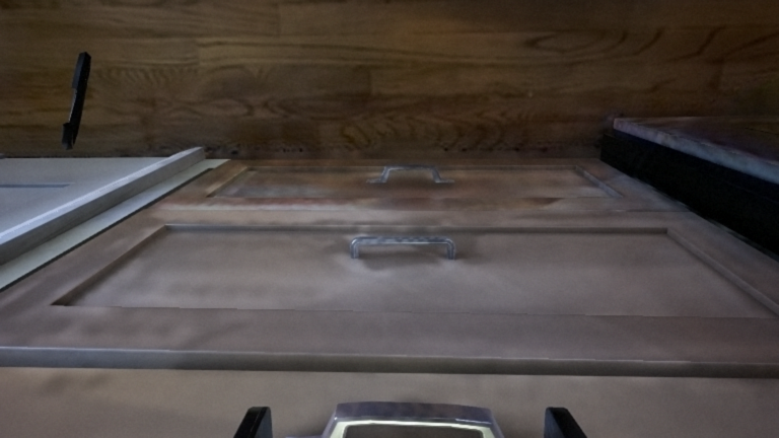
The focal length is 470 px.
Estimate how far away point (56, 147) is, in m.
1.01
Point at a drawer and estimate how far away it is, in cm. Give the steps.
Position in the image: (276, 183)
Endpoints: (189, 183), (643, 185)
Span in pixels = sqrt((643 - 189)**2 + (185 - 183)**2) = 454 px
True span ~ 67.5 cm
Depth = focal length * true span / span in pixels = 470 * 67.5 / 454 = 69.9 cm
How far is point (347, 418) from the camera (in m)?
0.21
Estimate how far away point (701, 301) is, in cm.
38.1
